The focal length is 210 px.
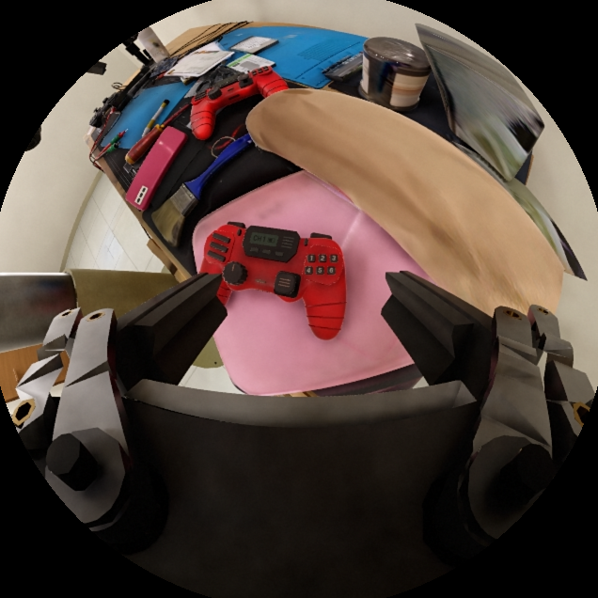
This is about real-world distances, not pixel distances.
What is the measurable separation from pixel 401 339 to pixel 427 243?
0.15m

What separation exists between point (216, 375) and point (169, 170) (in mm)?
1263

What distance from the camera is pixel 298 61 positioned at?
0.22 meters

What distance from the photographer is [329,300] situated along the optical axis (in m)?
0.19

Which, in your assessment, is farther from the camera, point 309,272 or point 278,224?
point 278,224

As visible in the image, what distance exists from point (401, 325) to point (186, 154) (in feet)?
1.25

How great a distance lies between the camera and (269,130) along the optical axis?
7.59 inches

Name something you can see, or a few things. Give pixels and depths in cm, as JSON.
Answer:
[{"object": "pink phone", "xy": [174, 142], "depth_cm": 25.3}, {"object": "brown slab", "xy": [435, 202], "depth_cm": 16.1}, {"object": "jar", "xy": [402, 79], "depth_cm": 14.5}, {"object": "grey panel", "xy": [460, 118], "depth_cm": 15.4}, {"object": "red game controller", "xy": [228, 255], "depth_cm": 19.7}]

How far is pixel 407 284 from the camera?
0.07m

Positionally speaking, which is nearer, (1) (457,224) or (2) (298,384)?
(1) (457,224)

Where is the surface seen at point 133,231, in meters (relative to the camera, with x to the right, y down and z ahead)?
(-1.337, -0.545, 1.320)

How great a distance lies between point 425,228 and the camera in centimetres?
17.3

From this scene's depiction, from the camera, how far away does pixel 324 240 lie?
0.621 feet

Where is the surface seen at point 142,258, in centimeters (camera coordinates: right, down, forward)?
(-119.2, -31.1, 131.2)

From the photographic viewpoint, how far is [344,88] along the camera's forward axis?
22.1cm

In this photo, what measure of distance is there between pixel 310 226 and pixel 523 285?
0.27 metres

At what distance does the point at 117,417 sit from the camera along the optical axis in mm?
14
